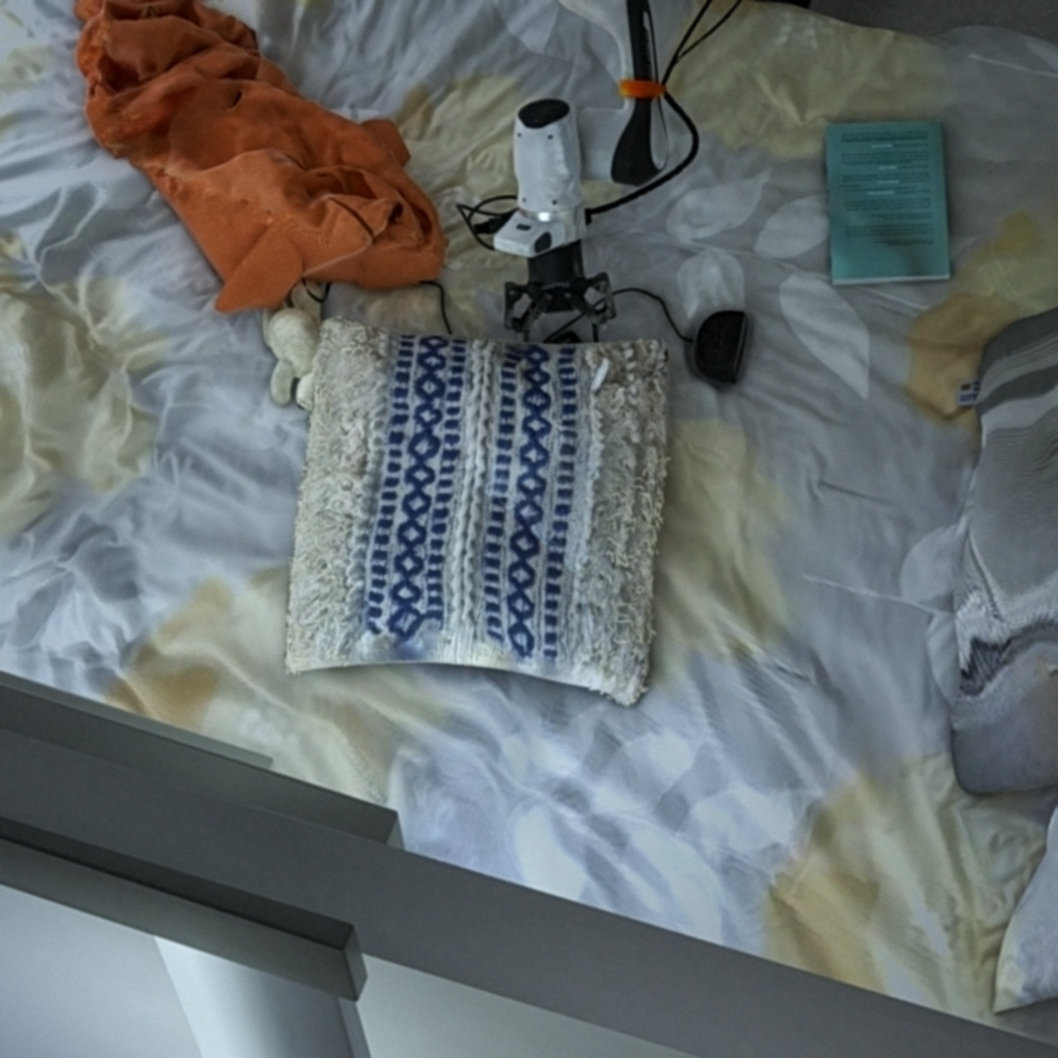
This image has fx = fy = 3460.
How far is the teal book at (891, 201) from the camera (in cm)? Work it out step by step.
Actual size ≈ 16.1 cm
Endpoints: (828, 205), (946, 198)
Size in pixels = sqrt((946 - 828)^2 + (205 - 198)^2) = 118 px
Depth = focal length * actual size / size in pixels = 3460 * 16.1 / 118 = 472.1 cm
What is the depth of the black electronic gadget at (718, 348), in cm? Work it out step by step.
Actual size ≈ 9.8 cm
Endpoints: (712, 380), (726, 310)
Size in pixels = sqrt((726 - 712)^2 + (380 - 310)^2) = 71 px
Depth = focal length * actual size / size in pixels = 3460 * 9.8 / 71 = 477.6 cm
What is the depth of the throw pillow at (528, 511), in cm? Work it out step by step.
Actual size ≈ 48.0 cm
Endpoints: (299, 491), (663, 523)
Size in pixels = sqrt((663 - 299)^2 + (523 - 491)^2) = 365 px
Depth = focal length * actual size / size in pixels = 3460 * 48.0 / 365 = 455.0 cm
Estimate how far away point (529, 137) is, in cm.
451.0
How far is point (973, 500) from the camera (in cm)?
448.1
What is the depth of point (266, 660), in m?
4.542
